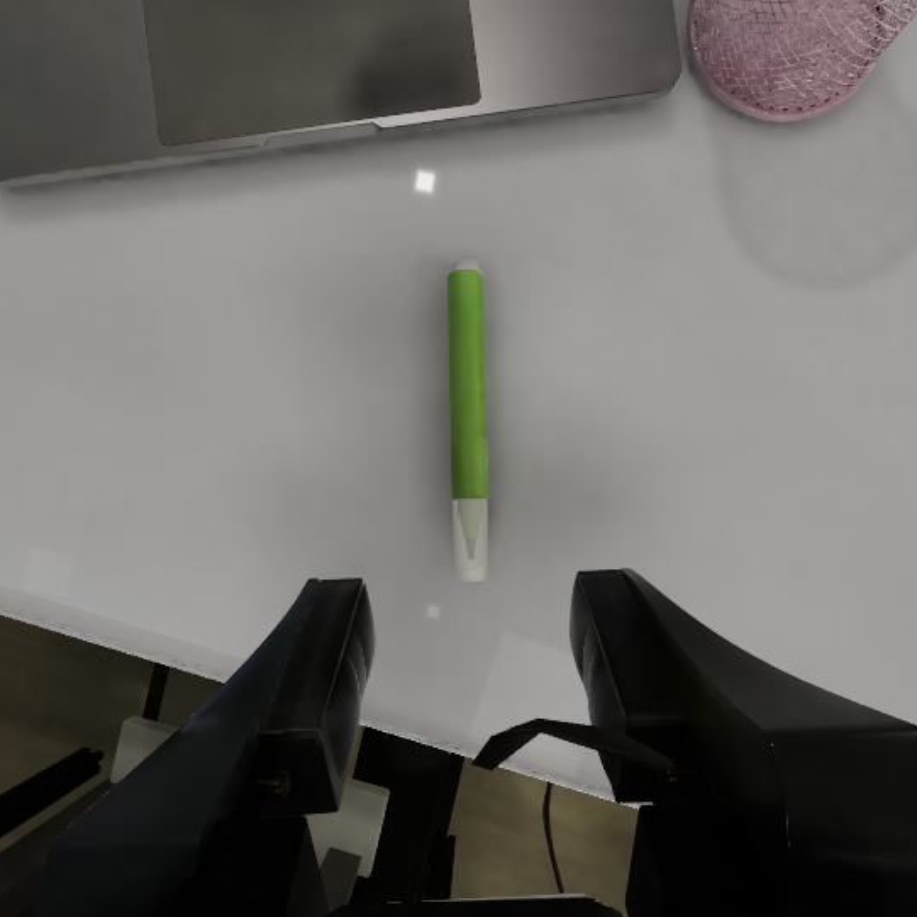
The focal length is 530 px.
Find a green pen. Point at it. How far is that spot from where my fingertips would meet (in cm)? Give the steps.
Where the fingertips would meet: pixel (471, 613), depth ≈ 12.4 cm
Green pen: pixel (477, 477), depth ≈ 20.8 cm
Forward = object depth - fingertip depth = 20.8 - 12.4 = 8.4 cm
Right of the fingertips ≈ 0.1 cm
Down from the fingertips ≈ -3.7 cm
Distance = √(forward² + right² + down²) = √(8.4² + 0.1² + (-3.7)²) = 9.2 cm
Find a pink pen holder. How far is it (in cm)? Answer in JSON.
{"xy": [772, 48], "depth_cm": 21.9}
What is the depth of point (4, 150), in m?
0.22
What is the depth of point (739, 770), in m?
0.07
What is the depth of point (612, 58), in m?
0.21
